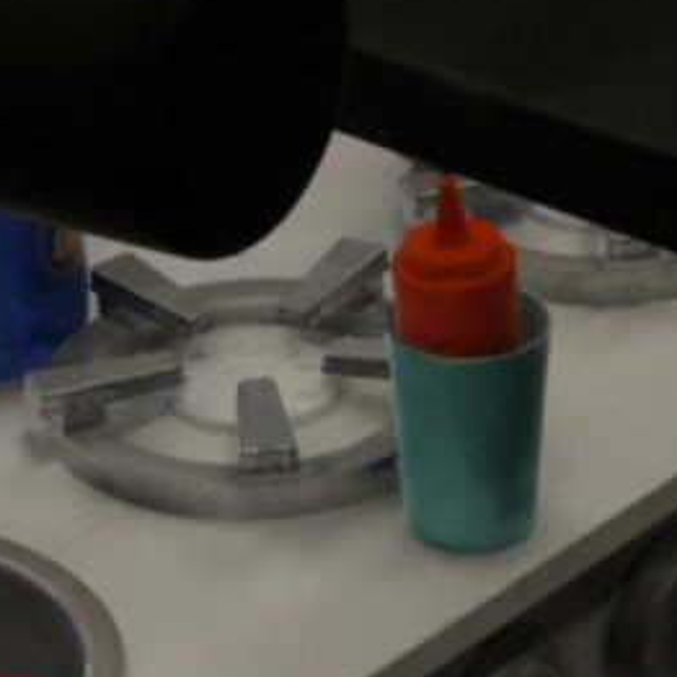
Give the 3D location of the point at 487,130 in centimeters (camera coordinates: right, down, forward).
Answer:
(2.3, -3.2, 53.2)

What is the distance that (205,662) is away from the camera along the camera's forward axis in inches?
37.25

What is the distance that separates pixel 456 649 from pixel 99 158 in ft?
1.981

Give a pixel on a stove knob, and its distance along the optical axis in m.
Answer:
[667, 618], 1.041 m

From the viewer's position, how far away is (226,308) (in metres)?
1.109

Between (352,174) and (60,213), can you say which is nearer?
(60,213)

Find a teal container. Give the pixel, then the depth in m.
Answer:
(476, 425), 0.965 m

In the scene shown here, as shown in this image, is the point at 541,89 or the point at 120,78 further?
the point at 541,89

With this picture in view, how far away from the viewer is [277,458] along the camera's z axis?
99.4 centimetres

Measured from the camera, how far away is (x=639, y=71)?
534 mm

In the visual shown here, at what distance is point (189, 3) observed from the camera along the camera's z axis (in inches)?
14.49

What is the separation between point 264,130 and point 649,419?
679 millimetres

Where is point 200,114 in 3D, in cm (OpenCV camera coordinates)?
(-1.5, -2.4, 37.2)

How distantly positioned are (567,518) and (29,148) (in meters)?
0.640

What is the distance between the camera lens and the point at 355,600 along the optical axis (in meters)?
0.971

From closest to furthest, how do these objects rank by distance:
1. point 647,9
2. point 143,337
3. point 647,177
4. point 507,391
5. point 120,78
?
point 120,78, point 647,177, point 647,9, point 507,391, point 143,337

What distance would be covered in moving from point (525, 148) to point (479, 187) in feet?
2.020

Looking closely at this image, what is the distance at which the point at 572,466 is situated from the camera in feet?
3.384

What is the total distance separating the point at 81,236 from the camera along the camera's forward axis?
109.2 cm
